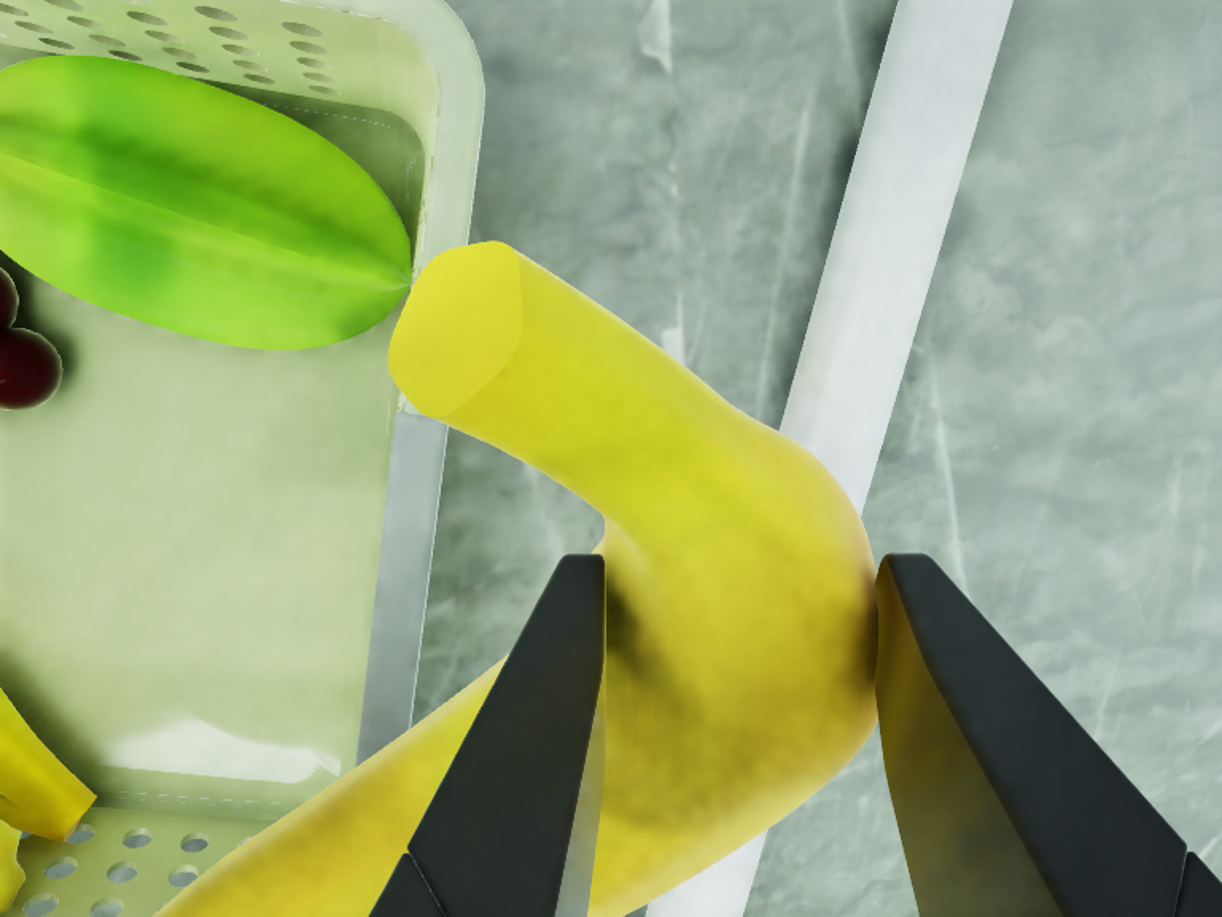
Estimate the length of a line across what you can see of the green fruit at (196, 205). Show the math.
Actual size ≈ 5.0 cm
Endpoints: (156, 326), (233, 94)
Apparent size = √((233 − 156)² + (326 − 94)²) = 244 px
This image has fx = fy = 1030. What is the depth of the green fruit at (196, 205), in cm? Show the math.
Distance from the camera = focal length × actual size ÷ apparent size = 1030 × 5.0 ÷ 244 = 21.1 cm
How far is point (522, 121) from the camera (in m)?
0.248
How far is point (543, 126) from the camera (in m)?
0.249
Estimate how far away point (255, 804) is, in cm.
27.4
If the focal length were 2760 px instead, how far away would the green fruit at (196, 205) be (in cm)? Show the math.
Distance from the camera = focal length × actual size ÷ apparent size = 2760 × 5.0 ÷ 244 = 56.6 cm
